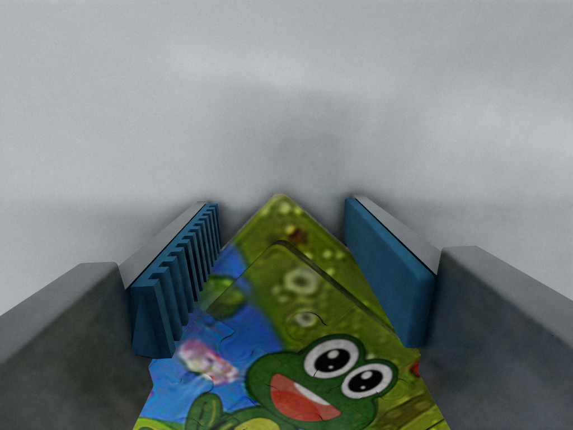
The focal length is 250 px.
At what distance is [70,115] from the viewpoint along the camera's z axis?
0.078 metres

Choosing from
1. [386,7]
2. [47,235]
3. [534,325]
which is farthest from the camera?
[47,235]

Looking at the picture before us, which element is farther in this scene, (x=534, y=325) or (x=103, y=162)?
(x=103, y=162)

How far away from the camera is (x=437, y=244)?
96mm

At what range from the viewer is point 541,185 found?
0.089 metres

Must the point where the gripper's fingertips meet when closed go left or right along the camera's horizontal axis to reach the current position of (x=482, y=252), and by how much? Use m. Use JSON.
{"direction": "right", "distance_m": 0.031}

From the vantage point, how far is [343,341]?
0.343 feet

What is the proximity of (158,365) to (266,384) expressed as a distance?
4.7 cm

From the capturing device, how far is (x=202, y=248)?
0.221 feet

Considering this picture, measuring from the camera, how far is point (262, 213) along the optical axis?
85 mm

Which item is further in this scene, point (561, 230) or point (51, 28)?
point (561, 230)

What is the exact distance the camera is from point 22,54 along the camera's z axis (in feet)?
0.238

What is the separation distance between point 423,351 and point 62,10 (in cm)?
12.1

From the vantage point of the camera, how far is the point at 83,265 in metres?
0.037

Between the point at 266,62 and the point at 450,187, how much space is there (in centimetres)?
7.4

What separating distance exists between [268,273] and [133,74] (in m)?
0.077

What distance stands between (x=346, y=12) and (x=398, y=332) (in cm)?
8.3

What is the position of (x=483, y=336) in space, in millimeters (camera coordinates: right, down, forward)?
(25, 15, 32)

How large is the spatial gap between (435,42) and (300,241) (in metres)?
0.073

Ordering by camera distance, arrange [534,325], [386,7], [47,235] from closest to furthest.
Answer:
[534,325], [386,7], [47,235]

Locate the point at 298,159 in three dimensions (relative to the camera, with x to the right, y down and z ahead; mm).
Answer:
(4, -19, 84)

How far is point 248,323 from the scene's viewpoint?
0.329 ft

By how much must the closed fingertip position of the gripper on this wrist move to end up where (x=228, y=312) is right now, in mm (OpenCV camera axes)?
(-21, 36, 9)

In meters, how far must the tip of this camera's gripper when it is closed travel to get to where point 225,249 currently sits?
0.022

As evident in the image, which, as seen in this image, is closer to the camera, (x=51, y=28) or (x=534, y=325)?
(x=534, y=325)

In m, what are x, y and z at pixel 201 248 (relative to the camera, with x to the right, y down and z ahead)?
(-0.022, 0.009, 0.066)

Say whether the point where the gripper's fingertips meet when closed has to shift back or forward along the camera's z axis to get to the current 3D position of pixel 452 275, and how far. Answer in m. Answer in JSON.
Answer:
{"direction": "back", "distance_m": 0.052}
